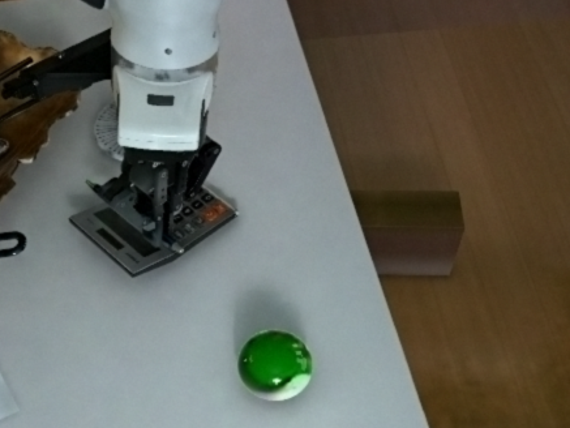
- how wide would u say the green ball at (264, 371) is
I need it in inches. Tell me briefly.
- The physical width of the green ball at (264, 371) comes out to 2.6 inches.
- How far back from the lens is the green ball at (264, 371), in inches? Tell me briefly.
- The depth of the green ball at (264, 371) is 32.6 inches.
